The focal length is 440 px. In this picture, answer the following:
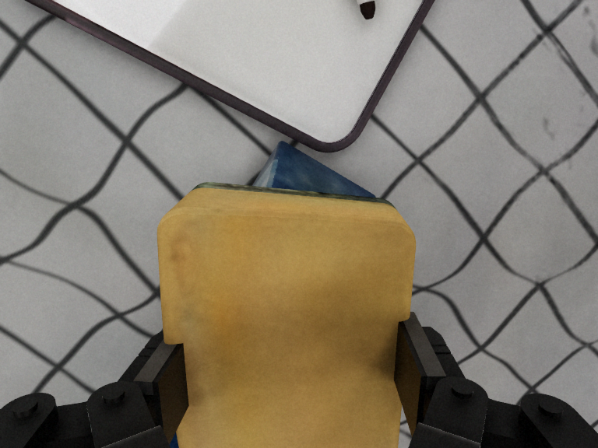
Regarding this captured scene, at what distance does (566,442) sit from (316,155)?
132 mm

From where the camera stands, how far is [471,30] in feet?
0.597

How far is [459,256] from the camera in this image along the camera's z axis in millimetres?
211

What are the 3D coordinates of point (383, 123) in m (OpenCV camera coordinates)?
(0.036, -0.043, 0.189)

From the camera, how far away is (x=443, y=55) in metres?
0.183

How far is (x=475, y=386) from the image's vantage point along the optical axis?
108 mm

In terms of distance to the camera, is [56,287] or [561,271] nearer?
[56,287]

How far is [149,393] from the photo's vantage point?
11.2 cm

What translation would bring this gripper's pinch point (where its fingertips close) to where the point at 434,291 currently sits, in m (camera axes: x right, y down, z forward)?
(0.068, -0.006, 0.065)

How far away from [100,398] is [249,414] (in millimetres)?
52

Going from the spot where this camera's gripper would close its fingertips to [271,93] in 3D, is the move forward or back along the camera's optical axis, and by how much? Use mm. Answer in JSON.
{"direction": "forward", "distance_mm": 22}

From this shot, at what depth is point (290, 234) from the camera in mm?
125

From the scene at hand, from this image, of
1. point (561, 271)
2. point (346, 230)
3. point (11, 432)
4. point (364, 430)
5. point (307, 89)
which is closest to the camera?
point (11, 432)

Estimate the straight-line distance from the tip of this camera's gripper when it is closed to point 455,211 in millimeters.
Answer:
101

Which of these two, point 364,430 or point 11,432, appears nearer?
point 11,432

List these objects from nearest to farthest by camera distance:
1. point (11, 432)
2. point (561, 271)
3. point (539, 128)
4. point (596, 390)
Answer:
point (11, 432), point (539, 128), point (561, 271), point (596, 390)

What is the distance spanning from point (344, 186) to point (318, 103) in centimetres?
3.6

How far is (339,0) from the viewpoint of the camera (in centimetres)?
16.6

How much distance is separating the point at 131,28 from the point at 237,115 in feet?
0.160

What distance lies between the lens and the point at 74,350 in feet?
0.660

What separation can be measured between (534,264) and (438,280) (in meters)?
0.049

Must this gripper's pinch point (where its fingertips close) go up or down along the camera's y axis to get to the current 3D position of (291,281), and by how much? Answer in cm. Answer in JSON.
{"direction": "up", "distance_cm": 2.2}

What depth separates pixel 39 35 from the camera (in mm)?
162

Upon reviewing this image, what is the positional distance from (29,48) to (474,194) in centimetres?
19.3

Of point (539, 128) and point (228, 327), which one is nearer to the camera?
point (228, 327)

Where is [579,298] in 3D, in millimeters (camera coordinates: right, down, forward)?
(145, 38, 226)

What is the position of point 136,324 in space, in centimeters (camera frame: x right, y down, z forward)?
(-7.4, 4.6, 20.1)
